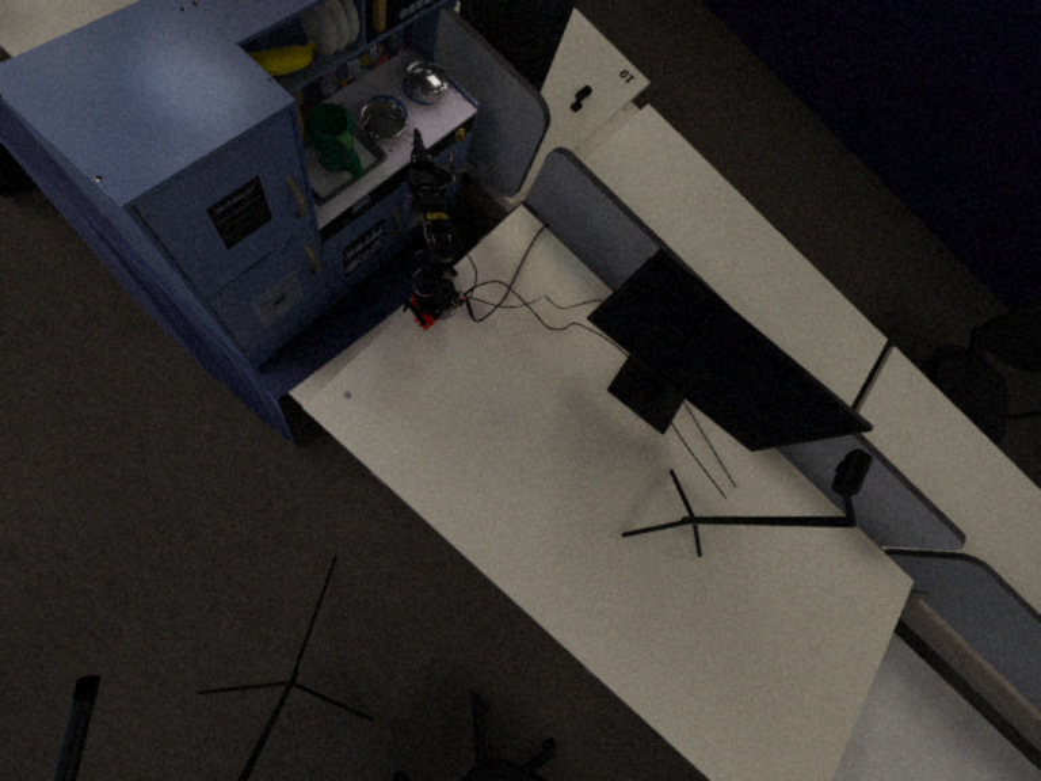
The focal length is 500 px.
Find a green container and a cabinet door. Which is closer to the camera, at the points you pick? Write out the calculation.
Green container: at (323, 153), depth: about 103.9 cm
Cabinet door: at (222, 190), depth: about 76.2 cm
Comparison: 76.2 < 103.9
Closer to the camera: cabinet door
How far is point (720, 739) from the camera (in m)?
1.198
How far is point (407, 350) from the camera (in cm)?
121.2
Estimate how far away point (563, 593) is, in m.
1.177
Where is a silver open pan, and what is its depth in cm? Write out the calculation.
Position in the image: (389, 118)
Edges: (362, 122), (406, 122)
Size in the image = 406 - 362 = 44 px
Real size: about 10.3 cm
Depth = focal length * real size / size in the image = 500 * 10.3 / 44 = 117.0 cm
